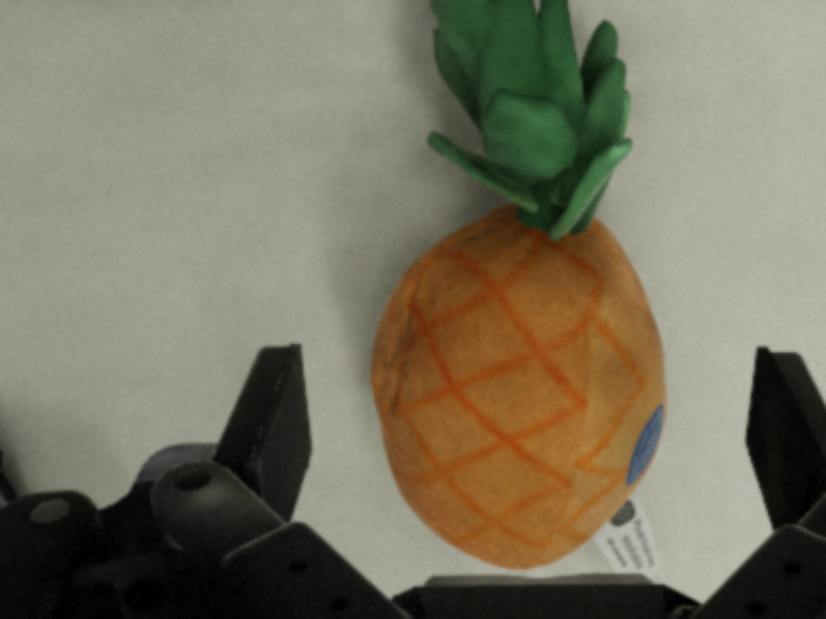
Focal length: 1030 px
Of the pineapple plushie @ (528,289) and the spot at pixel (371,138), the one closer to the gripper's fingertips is the pineapple plushie @ (528,289).
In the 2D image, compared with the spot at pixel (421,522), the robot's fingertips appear higher.
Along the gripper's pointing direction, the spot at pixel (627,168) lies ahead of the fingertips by 0.113 meters.
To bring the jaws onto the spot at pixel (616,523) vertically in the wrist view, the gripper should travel 0.104 meters down.
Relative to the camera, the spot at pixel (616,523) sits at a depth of 0.328 meters.
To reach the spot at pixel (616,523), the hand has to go right.
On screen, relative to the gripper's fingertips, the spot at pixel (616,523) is lower.
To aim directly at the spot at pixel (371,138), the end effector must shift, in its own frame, up.
